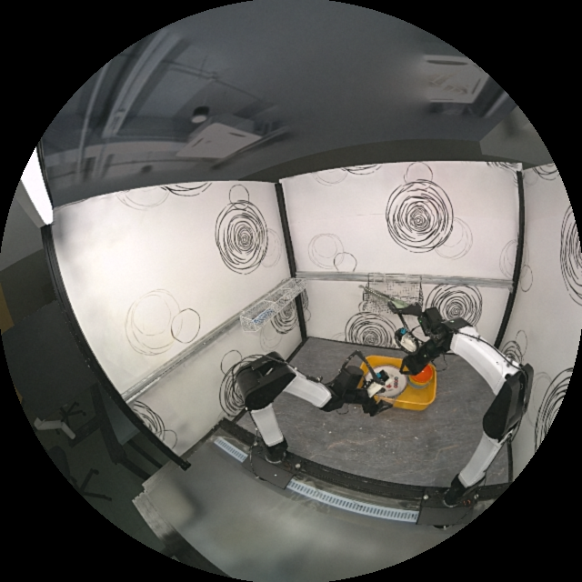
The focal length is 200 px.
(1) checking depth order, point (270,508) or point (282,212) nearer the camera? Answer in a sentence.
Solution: From the camera's viewpoint, the closer of point (270,508) and point (282,212) is point (270,508).
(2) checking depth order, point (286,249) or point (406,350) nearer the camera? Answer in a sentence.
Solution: From the camera's viewpoint, the closer of point (286,249) and point (406,350) is point (406,350).
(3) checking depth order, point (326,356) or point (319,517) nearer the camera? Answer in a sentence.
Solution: From the camera's viewpoint, the closer of point (326,356) and point (319,517) is point (319,517).
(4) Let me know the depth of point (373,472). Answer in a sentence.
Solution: The estimated depth of point (373,472) from the camera is 0.424m.
